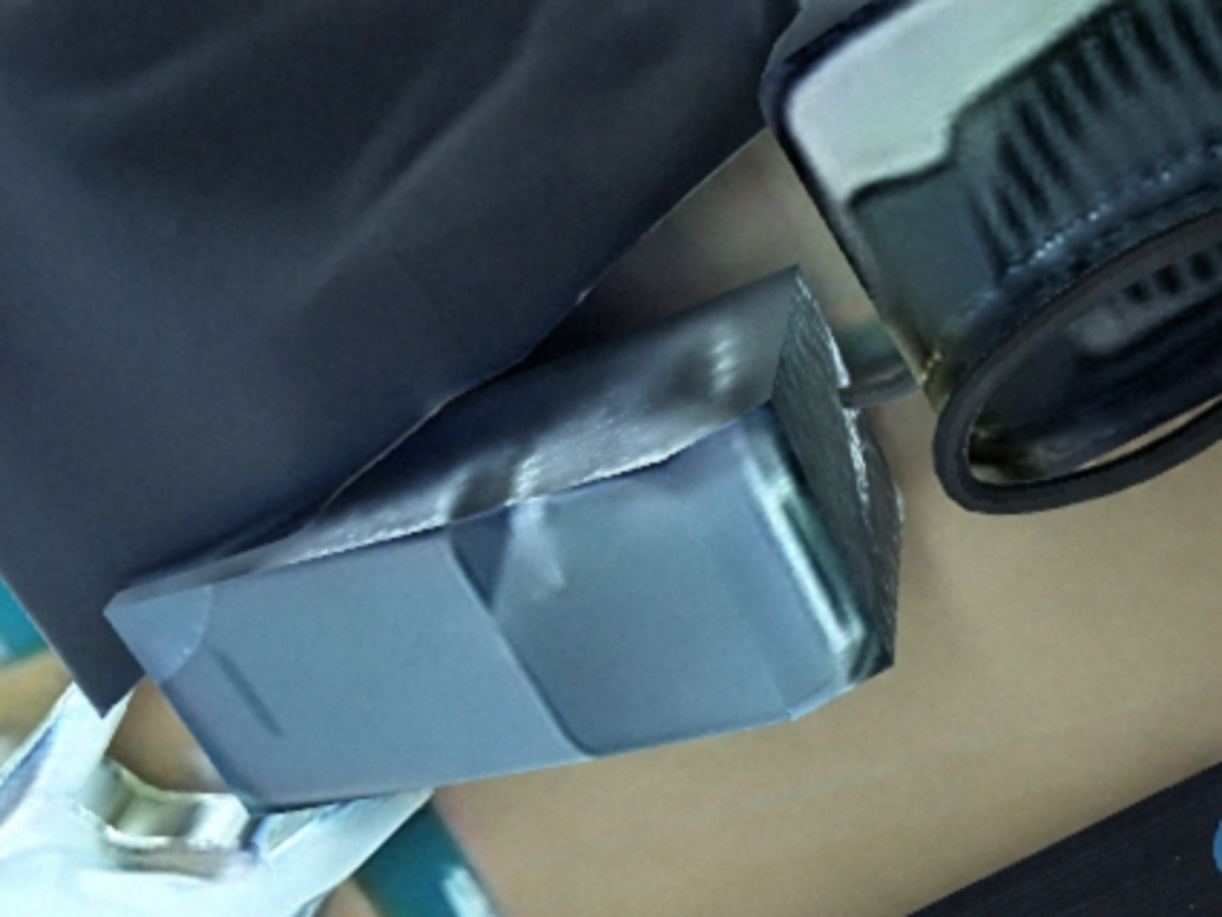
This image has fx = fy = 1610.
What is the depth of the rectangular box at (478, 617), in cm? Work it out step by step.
True size ≈ 13.6 cm
Edge pixels: (191, 732), (885, 455)
Size in pixels = √((885 - 191)² + (732 - 455)²) = 747 px
Depth = focal length × true size / size in pixels = 1610 × 13.6 / 747 = 29.3 cm
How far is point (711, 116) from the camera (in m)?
0.23
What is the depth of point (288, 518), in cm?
27.9
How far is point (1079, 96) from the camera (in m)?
0.21
